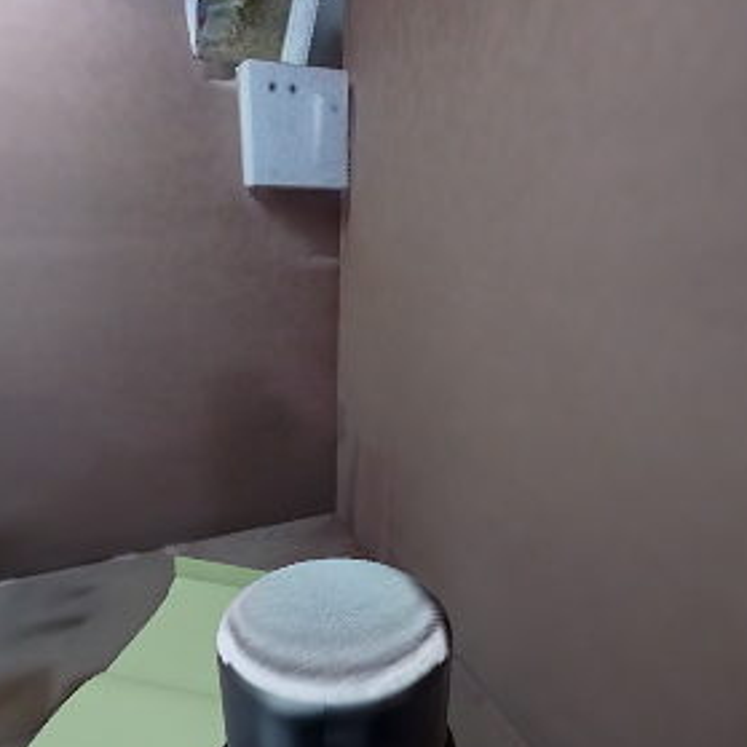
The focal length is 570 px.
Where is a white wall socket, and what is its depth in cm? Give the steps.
Pixel: (306, 156)
Edges: (238, 124), (347, 124)
Size in pixels = 347 − 238 = 109 px
Actual size ≈ 8.9 cm
Depth = focal length × actual size ÷ size in pixels = 570 × 8.9 ÷ 109 = 46.5 cm
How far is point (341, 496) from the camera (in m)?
0.65
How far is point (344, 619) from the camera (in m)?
0.14
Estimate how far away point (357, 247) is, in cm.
51.5
